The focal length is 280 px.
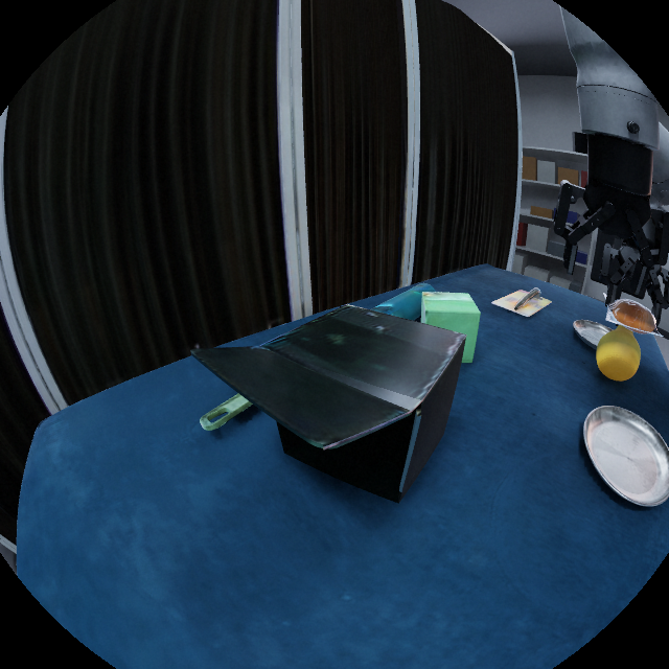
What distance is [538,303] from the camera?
0.496 m

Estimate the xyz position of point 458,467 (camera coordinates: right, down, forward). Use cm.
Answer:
(10.0, 10.8, 18.9)

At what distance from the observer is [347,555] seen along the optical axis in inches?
5.29

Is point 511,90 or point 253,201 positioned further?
point 511,90

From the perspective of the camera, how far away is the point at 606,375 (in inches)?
9.74

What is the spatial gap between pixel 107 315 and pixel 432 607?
509 millimetres

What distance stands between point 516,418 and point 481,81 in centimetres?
109.0

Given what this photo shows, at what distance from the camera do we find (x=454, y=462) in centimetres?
19.4

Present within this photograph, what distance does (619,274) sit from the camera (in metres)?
0.239

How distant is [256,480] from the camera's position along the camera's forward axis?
18.9 centimetres

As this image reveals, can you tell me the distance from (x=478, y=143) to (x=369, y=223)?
1.749 feet

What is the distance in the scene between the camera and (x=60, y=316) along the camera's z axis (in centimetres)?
27.4

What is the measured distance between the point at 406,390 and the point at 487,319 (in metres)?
0.389

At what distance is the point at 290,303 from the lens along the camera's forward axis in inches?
20.68

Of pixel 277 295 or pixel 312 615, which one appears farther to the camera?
pixel 277 295

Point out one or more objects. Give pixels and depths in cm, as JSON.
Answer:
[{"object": "silver plate", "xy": [612, 456], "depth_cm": 14.9}, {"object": "wrapped pastry", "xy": [639, 321], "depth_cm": 19.3}, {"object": "light green dustpan", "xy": [234, 406], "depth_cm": 23.5}, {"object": "yellow pear", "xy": [619, 360], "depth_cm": 21.7}, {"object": "black box", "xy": [381, 372], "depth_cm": 14.3}]

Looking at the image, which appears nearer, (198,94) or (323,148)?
(198,94)

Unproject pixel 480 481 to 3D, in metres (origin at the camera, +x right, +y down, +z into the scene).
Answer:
(0.114, 0.115, 0.173)
